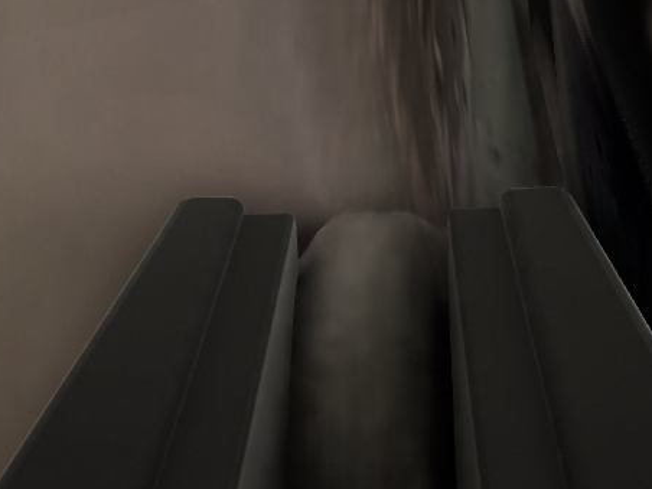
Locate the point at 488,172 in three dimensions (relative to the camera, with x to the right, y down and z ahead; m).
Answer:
(0.013, -0.006, 0.094)

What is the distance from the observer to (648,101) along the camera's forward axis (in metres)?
0.064

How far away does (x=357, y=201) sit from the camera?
0.274ft

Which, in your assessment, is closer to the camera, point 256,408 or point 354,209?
point 256,408

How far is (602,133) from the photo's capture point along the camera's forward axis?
0.246 feet

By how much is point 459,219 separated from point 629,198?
0.46 inches

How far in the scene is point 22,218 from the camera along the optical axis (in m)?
0.099

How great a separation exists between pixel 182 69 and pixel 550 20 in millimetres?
31

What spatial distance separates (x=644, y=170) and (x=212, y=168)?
0.035 metres

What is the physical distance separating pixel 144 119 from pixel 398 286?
3.6 cm

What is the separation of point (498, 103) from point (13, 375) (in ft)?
0.151

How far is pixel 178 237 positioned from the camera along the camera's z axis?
0.065m

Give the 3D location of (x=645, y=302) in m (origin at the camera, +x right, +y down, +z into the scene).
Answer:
(0.018, 0.003, 0.067)

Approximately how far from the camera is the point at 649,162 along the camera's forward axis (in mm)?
65

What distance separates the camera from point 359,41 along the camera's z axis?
9.3 cm

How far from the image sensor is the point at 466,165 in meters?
0.092

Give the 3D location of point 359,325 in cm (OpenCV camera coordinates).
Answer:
(0.2, 0.4, 6.6)

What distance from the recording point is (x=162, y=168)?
0.094 metres
